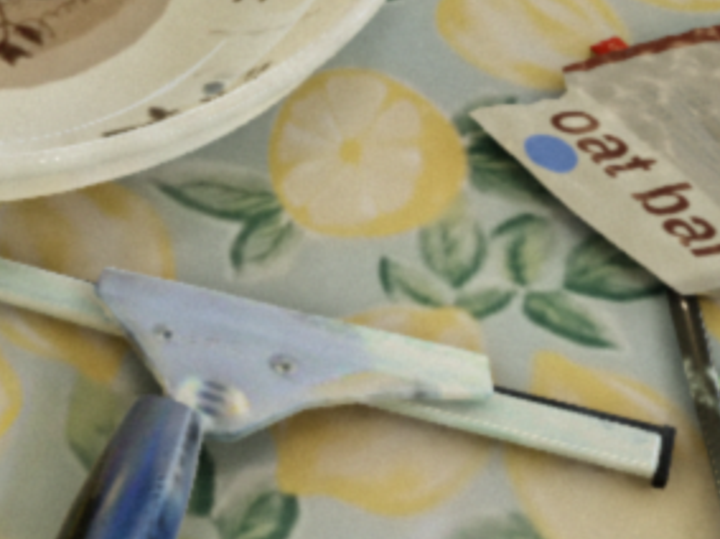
Question: What distance separates the spot at (535, 258) from the camera?
[A] 0.27 m
[B] 0.58 m
Answer: [B] 0.58 m

Question: Along the viewing direction, how far away is the spot at (146, 105)?
[A] 0.58 m
[B] 0.28 m
Answer: [A] 0.58 m

Question: Please report the distance between the lens and the spot at (538, 230).
[A] 0.58 m
[B] 0.95 m
Answer: [A] 0.58 m

